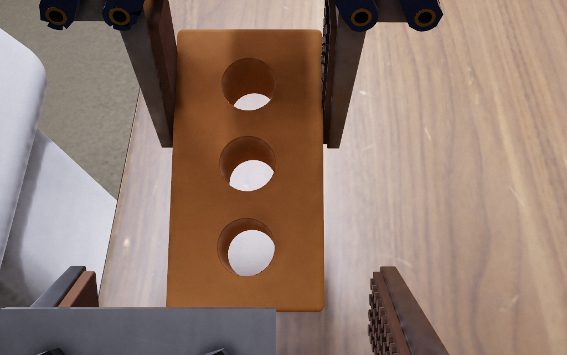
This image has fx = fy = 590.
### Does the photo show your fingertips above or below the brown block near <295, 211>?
Below.

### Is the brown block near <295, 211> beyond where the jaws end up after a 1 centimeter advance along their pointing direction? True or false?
True.

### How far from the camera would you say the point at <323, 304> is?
Around 19.5 centimeters.

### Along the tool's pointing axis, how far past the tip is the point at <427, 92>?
Around 19.5 centimeters.

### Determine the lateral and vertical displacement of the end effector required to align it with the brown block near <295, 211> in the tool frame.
Right 1.8 centimeters; up 1.3 centimeters.

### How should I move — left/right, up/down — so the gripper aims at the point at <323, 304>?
Right 2.7 centimeters; down 1.4 centimeters.

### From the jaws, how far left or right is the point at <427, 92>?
Right 10.2 centimeters.

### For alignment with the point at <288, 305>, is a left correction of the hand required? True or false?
False.

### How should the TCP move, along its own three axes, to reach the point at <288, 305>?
Right 1.6 centimeters; down 1.5 centimeters; forward 1.1 centimeters.

